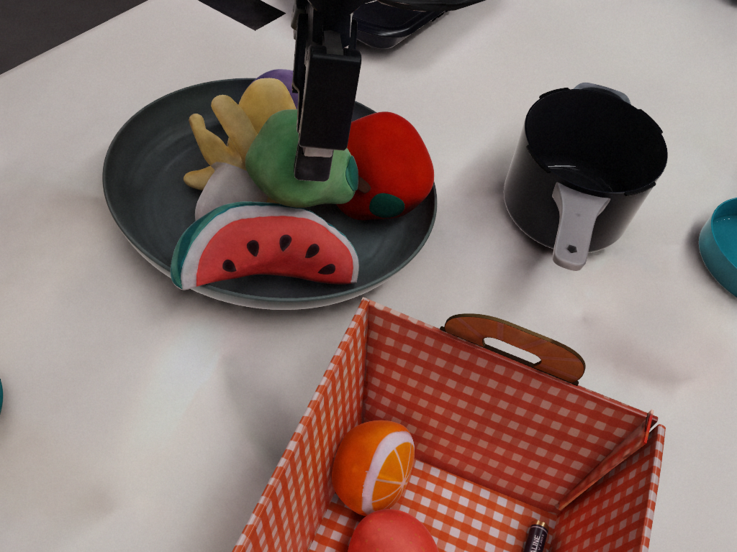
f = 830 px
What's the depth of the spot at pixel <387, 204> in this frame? around 61.6 centimetres
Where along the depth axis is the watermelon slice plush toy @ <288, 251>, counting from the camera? around 55.9 centimetres
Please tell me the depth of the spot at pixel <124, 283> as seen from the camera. around 58.1 centimetres
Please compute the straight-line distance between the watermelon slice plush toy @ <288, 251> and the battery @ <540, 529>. around 23.6 centimetres
